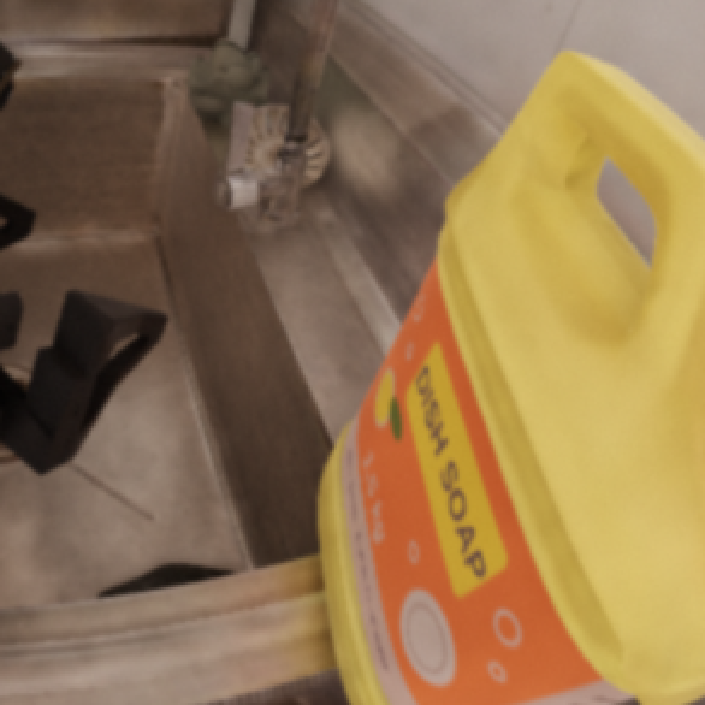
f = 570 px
What's the distance to point x=335, y=246 from the camera position? Report lengths in cm. Roughly is fine. Digits only. 40
Let me know the depth of the grey green cloth at x=208, y=95. Report lengths in cm. Roughly is fine. Digits only. 45
Can you tell if the yellow dish soap bottle at x=585, y=532 is more than 22 centimetres away from the camera? no
What's the camera's distance to point x=499, y=662? Report lengths in cm. Roughly is fine. Digits only. 12
Kindly provide the distance between point x=499, y=662 and point x=532, y=253. Report lengths in cm. Roughly is fine. Digits only. 10
Give the depth of point x=374, y=193 relative to the camera. Report lengths in cm. Roughly is fine. Digits only. 40
Estimate the camera's range to point x=229, y=270. Report lengths in cm. Roughly is fine. Digits only. 43
